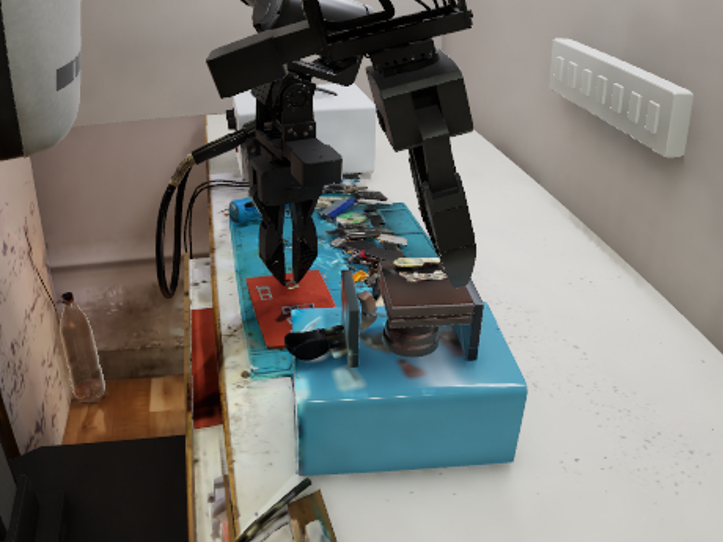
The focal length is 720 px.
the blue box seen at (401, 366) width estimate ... 0.21 m.
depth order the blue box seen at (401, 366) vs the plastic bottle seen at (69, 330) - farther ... The plastic bottle.
